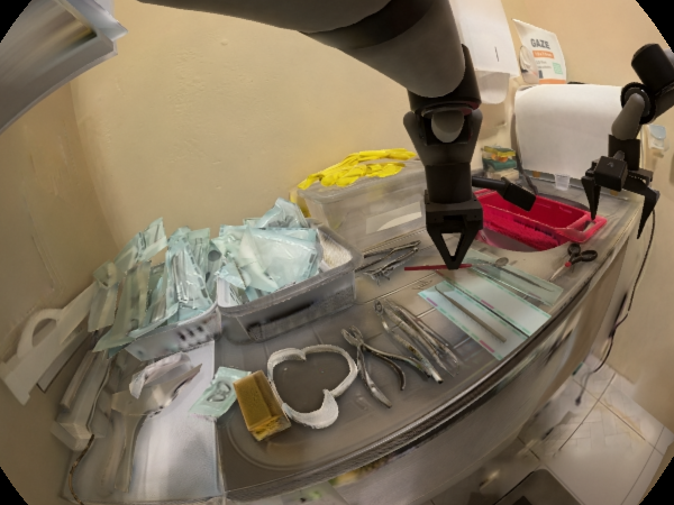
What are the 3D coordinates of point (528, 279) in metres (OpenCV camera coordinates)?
(0.269, 0.038, 0.316)

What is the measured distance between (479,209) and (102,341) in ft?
1.605

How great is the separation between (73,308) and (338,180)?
509mm

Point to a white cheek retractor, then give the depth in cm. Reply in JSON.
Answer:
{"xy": [319, 421], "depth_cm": 20.5}

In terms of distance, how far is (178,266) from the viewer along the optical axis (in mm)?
373

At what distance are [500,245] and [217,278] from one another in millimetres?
696

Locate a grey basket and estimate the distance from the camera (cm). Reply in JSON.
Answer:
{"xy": [297, 310], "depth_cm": 33.6}

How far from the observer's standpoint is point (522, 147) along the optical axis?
727 millimetres

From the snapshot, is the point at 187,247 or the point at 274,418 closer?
the point at 274,418

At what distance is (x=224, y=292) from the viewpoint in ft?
1.095

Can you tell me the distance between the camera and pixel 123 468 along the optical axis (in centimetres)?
15.1

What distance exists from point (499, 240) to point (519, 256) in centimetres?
34.1

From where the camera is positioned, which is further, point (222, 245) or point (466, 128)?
point (222, 245)

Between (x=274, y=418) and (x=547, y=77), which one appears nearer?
(x=274, y=418)

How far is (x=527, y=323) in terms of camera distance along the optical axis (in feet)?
0.836

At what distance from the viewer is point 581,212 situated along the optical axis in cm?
45.7

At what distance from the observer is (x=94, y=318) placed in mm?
287

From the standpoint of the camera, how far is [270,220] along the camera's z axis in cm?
48.4

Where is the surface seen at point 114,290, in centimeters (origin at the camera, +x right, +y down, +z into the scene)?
(-37.0, 6.2, 34.3)
